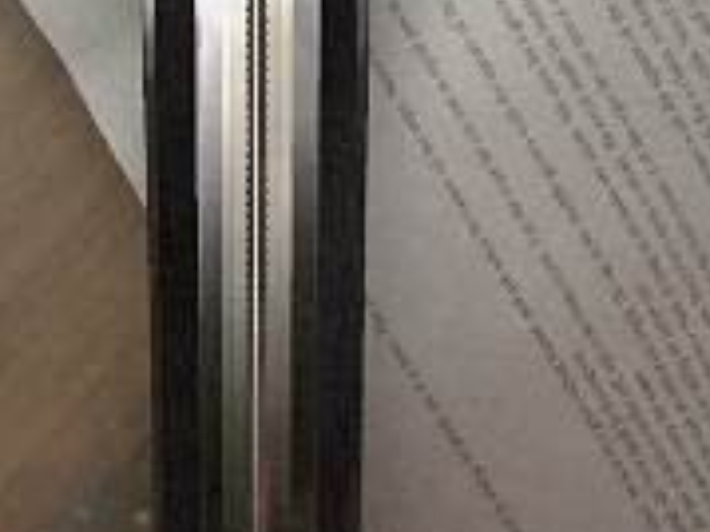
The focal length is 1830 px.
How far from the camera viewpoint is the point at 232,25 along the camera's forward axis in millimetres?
266

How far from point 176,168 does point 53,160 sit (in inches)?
1.76

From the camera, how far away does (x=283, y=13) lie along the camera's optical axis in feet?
0.87

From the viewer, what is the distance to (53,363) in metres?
0.33

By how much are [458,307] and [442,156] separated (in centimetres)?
2.4

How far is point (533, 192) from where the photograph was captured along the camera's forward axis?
0.29m

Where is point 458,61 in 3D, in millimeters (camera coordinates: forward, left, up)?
(287, -16, 32)

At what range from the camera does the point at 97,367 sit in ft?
1.08

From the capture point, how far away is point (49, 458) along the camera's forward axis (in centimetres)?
33.2

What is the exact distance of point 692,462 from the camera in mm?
314

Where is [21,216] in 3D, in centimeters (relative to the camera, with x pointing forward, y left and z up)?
(32.2, 5.9, 0.9)

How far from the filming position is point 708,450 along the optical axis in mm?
314

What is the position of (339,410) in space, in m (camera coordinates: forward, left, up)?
(0.289, 0.003, -0.023)

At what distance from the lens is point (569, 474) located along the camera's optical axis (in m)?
0.31
